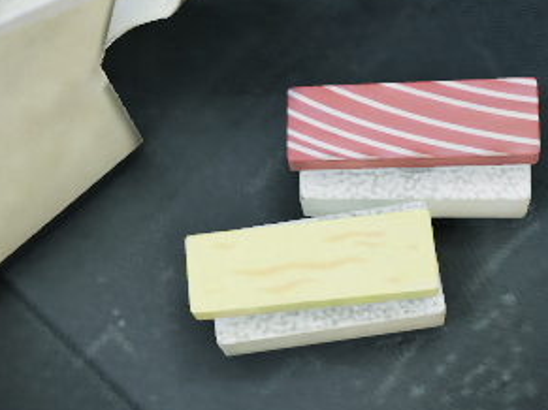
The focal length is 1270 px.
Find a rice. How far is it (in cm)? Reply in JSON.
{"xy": [422, 311], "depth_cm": 38.7}
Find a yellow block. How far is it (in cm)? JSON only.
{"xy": [304, 269], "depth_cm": 38.5}
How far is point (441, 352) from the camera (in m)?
0.404
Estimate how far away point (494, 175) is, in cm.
39.3
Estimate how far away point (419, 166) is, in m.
0.396
